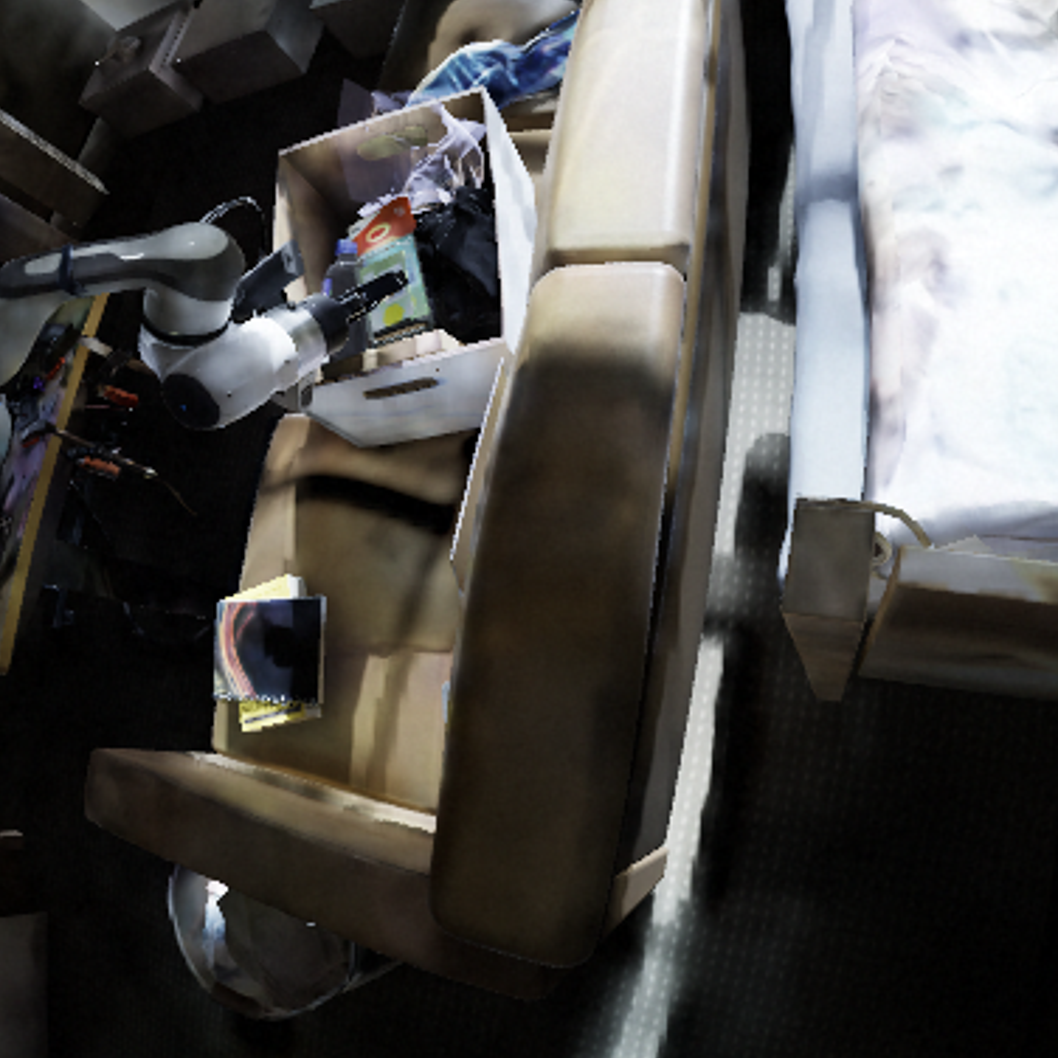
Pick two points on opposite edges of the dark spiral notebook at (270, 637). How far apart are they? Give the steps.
Real size: about 15.3 cm
Edges: (270, 600), (270, 706)
Apparent size = 706 - 600 = 106 px
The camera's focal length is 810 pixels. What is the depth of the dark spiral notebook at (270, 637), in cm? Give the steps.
Distance from the camera = focal length * real size / apparent size = 810 * 15.3 / 106 = 116.9 cm
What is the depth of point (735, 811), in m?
1.343
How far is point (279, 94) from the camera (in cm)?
222.4
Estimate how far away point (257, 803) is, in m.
0.949
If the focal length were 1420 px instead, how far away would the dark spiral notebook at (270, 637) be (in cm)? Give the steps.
Distance from the camera = focal length * real size / apparent size = 1420 * 15.3 / 106 = 205.0 cm
